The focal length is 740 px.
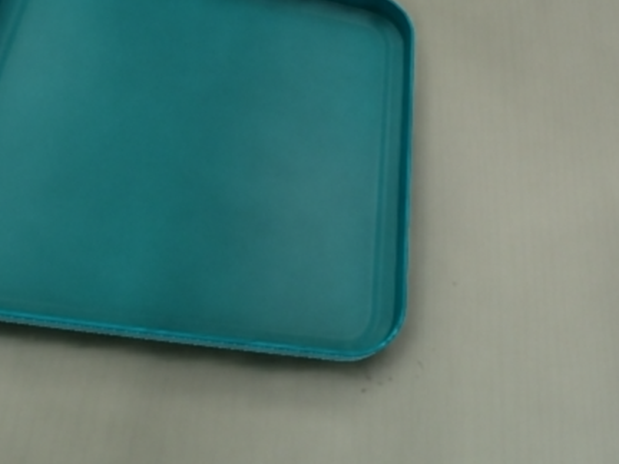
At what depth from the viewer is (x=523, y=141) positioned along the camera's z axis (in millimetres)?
356

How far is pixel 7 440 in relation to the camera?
0.262 m

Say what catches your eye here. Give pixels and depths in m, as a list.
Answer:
- teal tray [101,156]: 0.310 m

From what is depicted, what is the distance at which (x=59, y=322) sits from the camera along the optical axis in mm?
266

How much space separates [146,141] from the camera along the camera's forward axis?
0.317m

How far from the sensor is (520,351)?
0.309m

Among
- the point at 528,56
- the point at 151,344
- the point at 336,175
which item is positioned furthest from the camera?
the point at 528,56

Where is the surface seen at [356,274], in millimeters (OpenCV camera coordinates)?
(20, 17, 309)

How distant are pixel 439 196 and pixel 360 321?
72 millimetres

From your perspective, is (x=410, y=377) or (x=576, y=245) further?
(x=576, y=245)

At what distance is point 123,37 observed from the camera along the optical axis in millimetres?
335

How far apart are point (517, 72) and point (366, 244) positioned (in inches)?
5.30

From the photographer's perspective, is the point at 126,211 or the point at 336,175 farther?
the point at 336,175

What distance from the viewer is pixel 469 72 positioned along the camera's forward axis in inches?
14.46

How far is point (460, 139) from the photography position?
0.349 meters

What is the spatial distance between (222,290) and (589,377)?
158 mm

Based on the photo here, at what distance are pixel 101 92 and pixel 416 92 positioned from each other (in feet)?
0.469

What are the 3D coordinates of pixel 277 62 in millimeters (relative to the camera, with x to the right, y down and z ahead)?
(-15, -79, 346)
